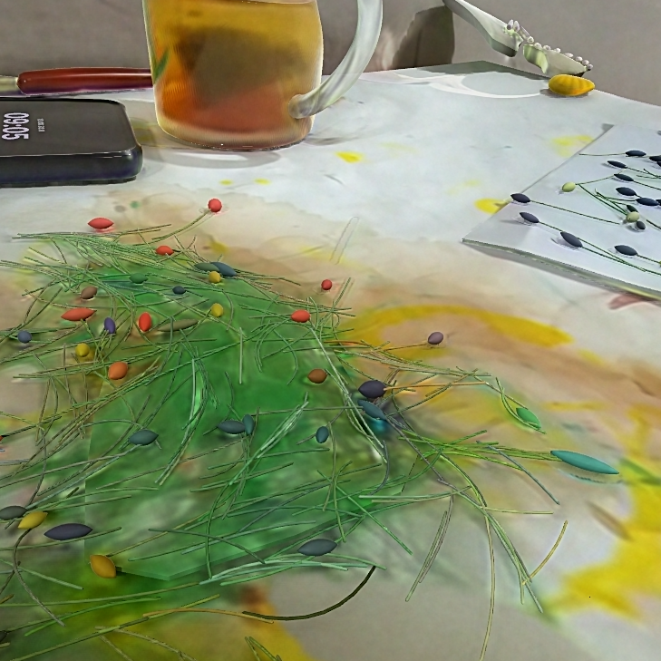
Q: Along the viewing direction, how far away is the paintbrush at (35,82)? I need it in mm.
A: 349
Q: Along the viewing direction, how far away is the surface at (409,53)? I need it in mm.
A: 514
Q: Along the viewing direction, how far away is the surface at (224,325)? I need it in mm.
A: 170
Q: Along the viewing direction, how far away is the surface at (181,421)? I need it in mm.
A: 139
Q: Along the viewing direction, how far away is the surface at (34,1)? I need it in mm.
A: 352
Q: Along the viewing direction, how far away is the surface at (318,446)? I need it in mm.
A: 138
